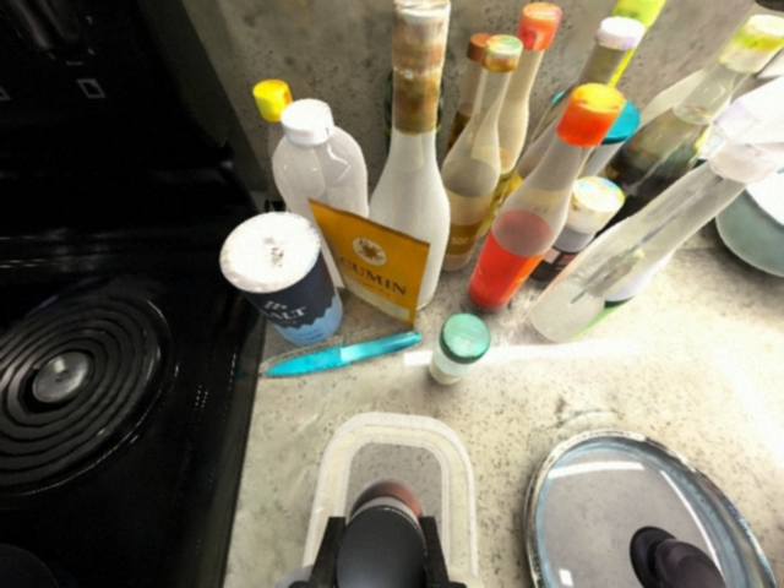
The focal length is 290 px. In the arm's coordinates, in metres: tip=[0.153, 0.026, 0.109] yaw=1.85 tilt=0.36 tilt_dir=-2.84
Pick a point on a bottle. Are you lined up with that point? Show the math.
Bottle: pixel (534, 226)
Where the gripper would land: (384, 525)
Offset right in the picture ≈ 0.121 m
Offset up in the picture ≈ 0.195 m
Picture right, in the arm's axes = (cos(yaw), sin(yaw)) = (cos(1.85), sin(1.85)) = (-0.276, 0.961)
Picture up, in the arm's axes = (-sin(yaw), cos(yaw)) = (-0.961, -0.276)
Move = offset right × picture right + offset up × picture up = 0.121 × (-0.276, 0.961) + 0.195 × (-0.961, -0.276) = (-0.221, 0.062) m
Target = tip + move = (0.153, 0.026) + (-0.221, 0.062) = (-0.068, 0.088) m
Distance to move = √((-0.221)² + 0.062²) = 0.230 m
Lined up (within 0.02 m)? 0.230 ≥ 0.02, so no
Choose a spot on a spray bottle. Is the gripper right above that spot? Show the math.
Spray bottle: pixel (602, 261)
Where the gripper would land: (384, 525)
Offset right in the picture ≈ 0.186 m
Offset up in the picture ≈ 0.178 m
Picture right, in the arm's axes = (cos(yaw), sin(yaw)) = (cos(1.85), sin(1.85)) = (-0.276, 0.961)
Picture up, in the arm's axes = (-sin(yaw), cos(yaw)) = (-0.961, -0.276)
Move = offset right × picture right + offset up × picture up = 0.186 × (-0.276, 0.961) + 0.178 × (-0.961, -0.276) = (-0.222, 0.130) m
Target = tip + move = (0.153, 0.026) + (-0.222, 0.130) = (-0.069, 0.156) m
Distance to move = √((-0.222)² + 0.130²) = 0.257 m
Lined up (within 0.02 m)? 0.257 ≥ 0.02, so no
